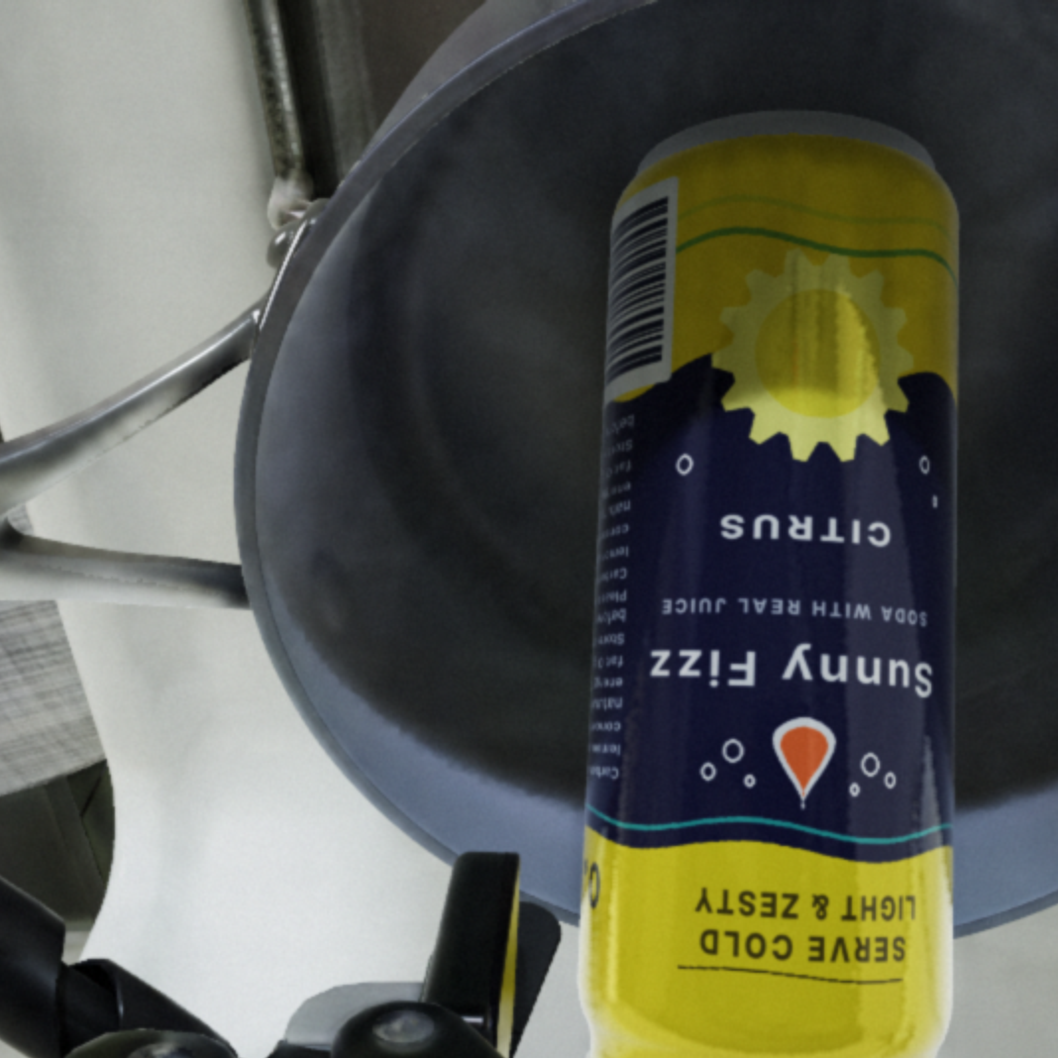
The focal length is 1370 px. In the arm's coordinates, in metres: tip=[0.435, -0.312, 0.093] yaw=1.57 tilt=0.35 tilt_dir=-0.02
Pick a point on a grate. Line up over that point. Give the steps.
Grate: at (266, 64)
Spot straight below the gripper: (798, 773)
Offset right in the picture ≈ -0.101 m
Offset up in the picture ≈ 0.058 m
Picture right, in the arm's axes = (cos(yaw), sin(yaw)) = (cos(1.57), sin(1.57)) = (0.001, 1.000)
Picture up, in the arm's axes = (-sin(yaw), cos(yaw)) = (-1.000, 0.001)
Move = offset right * picture right + offset up * picture up = -0.101 * (0.001, 1.000) + 0.058 * (-1.000, 0.001) = (-0.058, -0.101) m
New position = tip + move = (0.435, -0.312) + (-0.058, -0.101) = (0.377, -0.413) m
Length of the move = sqrt((-0.058)^2 + (-0.101)^2) = 0.116 m
Lined up before the move (within 0.02 m)? 0.116 >= 0.02, so no
